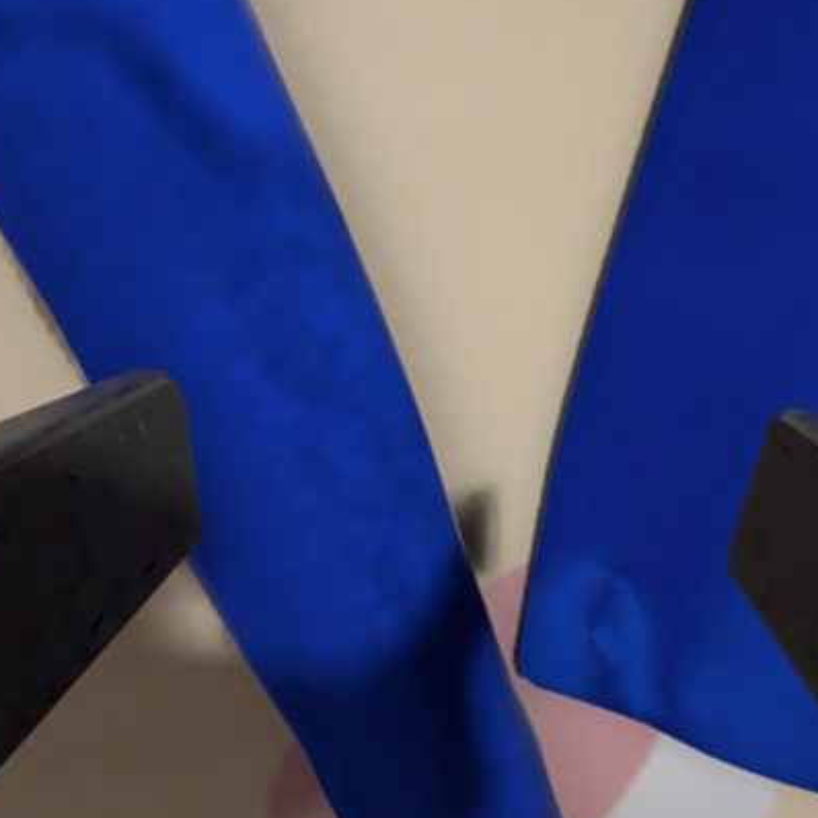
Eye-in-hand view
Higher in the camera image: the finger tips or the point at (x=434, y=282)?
The point at (x=434, y=282).

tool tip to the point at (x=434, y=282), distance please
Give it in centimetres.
7.1 cm.

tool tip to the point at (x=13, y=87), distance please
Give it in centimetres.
9.1 cm.

